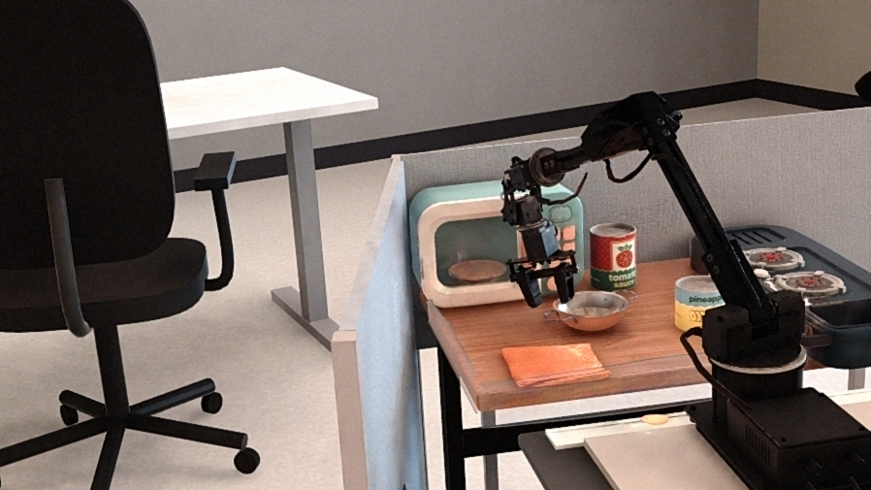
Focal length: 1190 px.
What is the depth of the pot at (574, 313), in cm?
151.5
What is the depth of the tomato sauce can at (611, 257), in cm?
162.0
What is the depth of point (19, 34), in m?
2.205
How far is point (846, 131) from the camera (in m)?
1.787
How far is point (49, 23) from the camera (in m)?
2.199
